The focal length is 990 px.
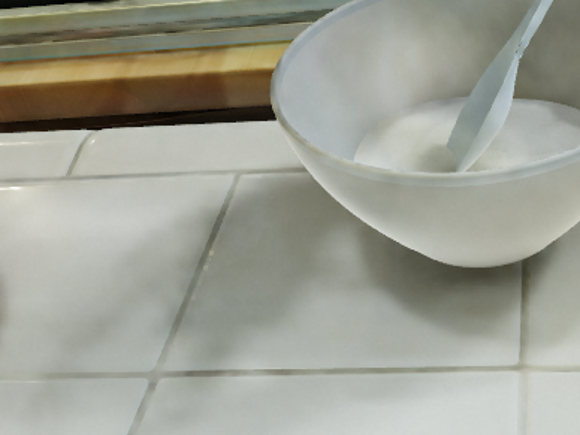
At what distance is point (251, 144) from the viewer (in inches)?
15.81

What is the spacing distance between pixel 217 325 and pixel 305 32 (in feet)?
0.33

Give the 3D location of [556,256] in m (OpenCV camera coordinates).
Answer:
(0.087, 0.013, 0.315)

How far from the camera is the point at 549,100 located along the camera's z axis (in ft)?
1.14

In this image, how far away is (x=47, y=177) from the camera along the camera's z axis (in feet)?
1.36

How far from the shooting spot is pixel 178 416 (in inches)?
11.62

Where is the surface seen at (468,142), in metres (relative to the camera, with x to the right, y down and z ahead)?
(0.060, -0.025, 0.329)

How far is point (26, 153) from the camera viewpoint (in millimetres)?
429

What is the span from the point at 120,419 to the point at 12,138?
0.18 meters

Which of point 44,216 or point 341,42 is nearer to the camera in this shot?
point 341,42

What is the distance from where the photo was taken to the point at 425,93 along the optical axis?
361 mm

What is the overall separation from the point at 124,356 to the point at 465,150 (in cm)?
12.8

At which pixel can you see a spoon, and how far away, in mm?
(479, 112), 327 mm

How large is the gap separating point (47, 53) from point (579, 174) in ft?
1.92

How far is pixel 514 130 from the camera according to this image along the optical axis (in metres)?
0.33

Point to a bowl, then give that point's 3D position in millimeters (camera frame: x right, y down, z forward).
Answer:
(474,217), at (50, 0, 267)

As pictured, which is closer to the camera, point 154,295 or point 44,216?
point 154,295

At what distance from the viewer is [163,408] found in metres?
0.30
